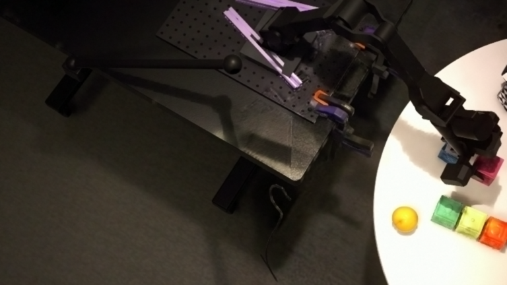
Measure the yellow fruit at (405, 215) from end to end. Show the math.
Real size ~ 5.9 cm
Endpoints: (405, 206), (405, 232)
Size in pixels = 232 - 206 = 26 px
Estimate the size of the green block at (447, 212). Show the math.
Real size ~ 5.5 cm
Endpoints: (435, 207), (458, 217)
Size in pixels = sqrt((458 - 435)**2 + (217 - 207)**2) = 25 px
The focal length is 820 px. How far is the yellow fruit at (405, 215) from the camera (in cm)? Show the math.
Distance from the camera = focal length * real size / size in pixels = 820 * 5.9 / 26 = 186.1 cm
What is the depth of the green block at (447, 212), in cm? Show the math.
Distance from the camera = focal length * real size / size in pixels = 820 * 5.5 / 25 = 180.4 cm
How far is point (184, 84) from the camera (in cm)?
201.6
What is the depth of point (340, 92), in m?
2.003
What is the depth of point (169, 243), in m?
2.732
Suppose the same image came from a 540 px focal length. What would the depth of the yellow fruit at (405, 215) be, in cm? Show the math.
Distance from the camera = focal length * real size / size in pixels = 540 * 5.9 / 26 = 122.5 cm
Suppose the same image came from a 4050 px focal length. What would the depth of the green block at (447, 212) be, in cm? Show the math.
Distance from the camera = focal length * real size / size in pixels = 4050 * 5.5 / 25 = 891.0 cm
